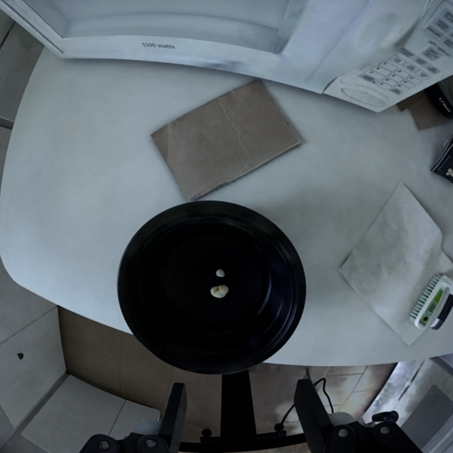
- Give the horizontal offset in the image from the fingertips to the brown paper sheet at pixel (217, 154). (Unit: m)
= left 0.020
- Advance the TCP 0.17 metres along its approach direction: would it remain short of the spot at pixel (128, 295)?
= no
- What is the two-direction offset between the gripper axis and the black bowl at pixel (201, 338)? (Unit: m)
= left 0.038, down 0.054
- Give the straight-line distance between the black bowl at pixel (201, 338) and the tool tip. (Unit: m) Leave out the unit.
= 0.147
